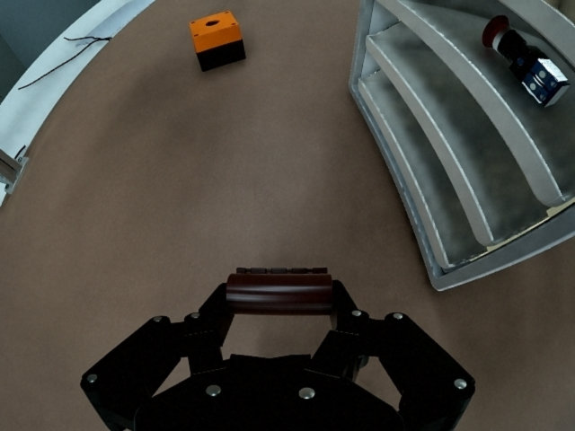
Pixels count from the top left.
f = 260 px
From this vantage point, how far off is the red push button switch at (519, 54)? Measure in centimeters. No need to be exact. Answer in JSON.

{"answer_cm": 12}

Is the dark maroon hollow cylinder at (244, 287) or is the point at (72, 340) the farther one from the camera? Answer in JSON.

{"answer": "point at (72, 340)"}

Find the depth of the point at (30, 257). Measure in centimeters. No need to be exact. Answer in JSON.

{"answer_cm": 26}

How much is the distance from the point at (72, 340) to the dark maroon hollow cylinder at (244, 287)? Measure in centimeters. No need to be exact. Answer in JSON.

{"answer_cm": 27}

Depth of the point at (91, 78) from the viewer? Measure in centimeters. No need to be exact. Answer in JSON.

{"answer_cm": 41}

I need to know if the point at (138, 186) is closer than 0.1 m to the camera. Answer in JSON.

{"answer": false}

